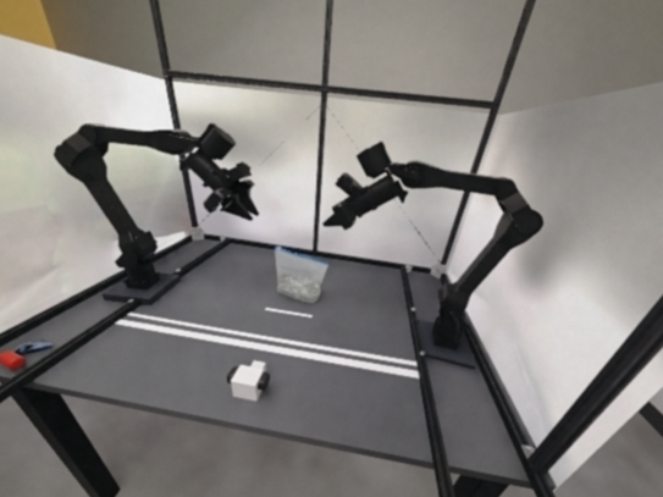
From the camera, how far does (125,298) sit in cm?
74.2

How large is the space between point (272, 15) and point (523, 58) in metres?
1.65

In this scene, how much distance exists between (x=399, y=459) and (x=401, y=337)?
0.30 m

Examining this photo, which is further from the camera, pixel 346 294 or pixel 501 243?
pixel 346 294

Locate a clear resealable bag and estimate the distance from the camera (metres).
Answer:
(298, 275), 0.794 metres

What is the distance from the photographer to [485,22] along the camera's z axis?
4.937ft

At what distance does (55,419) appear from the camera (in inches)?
26.56

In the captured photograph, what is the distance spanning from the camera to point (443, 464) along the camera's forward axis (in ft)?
1.33

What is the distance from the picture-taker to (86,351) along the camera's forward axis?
0.59m

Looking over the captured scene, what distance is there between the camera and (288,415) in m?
0.48

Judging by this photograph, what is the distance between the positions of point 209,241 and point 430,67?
1.77m

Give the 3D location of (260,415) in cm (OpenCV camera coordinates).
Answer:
(-13.9, 33.4, 47.7)

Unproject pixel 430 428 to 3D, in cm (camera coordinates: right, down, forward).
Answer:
(19.4, 35.3, 45.5)

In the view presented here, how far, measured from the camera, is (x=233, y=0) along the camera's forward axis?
1.70 metres

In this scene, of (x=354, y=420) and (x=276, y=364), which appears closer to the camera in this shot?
(x=354, y=420)

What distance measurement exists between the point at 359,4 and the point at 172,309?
6.666ft

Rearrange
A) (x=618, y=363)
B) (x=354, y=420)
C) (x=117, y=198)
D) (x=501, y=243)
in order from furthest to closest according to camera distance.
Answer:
(x=117, y=198) → (x=501, y=243) → (x=354, y=420) → (x=618, y=363)

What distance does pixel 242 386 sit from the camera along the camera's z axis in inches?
19.27
